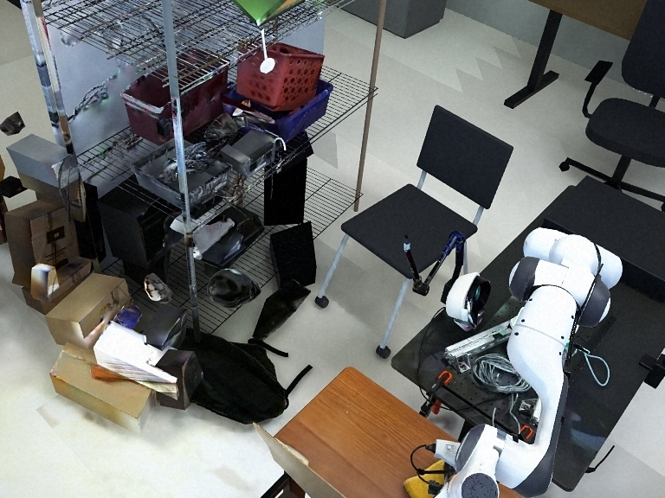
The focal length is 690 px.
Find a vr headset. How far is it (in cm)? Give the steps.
Position in the image: (463, 292)
Edges: (458, 325), (476, 272)
Apparent size = sqrt((476 - 458)**2 + (325 - 272)**2) = 56 px
Actual size ~ 17.7 cm
Depth = focal length * actual size / apparent size = 690 * 17.7 / 56 = 218.1 cm
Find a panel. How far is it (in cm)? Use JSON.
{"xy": [307, 480], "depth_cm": 163.9}
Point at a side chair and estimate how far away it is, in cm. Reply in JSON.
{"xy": [462, 162], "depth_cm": 286.4}
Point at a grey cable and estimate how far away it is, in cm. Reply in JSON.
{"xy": [509, 388], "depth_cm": 195.3}
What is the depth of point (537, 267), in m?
1.518
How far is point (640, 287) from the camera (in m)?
2.318
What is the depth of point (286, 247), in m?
3.200
